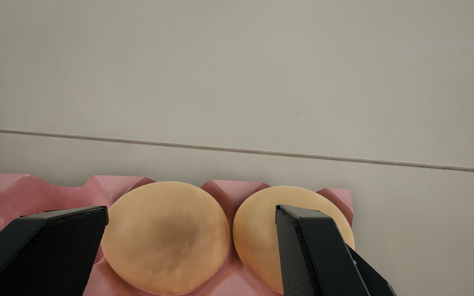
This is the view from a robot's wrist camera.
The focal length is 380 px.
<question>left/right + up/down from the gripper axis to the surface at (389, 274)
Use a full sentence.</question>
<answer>The lateral and vertical move bringing the gripper in line with the surface at (389, 274) is 8.2 cm right and 5.7 cm down.</answer>
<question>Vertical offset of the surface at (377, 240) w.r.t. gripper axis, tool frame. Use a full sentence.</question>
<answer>In the gripper's frame, the surface at (377, 240) sits relative to its pointing line, up or down, at 4.8 cm down.</answer>
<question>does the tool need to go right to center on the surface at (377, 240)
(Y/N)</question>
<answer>Y.</answer>
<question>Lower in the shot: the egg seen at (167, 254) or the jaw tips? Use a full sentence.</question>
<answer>In the shot, the egg seen at (167, 254) appears lower than the jaw tips.</answer>
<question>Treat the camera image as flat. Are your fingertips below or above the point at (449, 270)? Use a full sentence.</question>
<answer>The fingertips appear above the point at (449, 270) in the camera image.</answer>
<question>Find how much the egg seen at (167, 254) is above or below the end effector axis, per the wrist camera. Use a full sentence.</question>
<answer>In the eye-in-hand camera, the up/down gap between the gripper's aim and the egg seen at (167, 254) is 1.8 cm down.</answer>
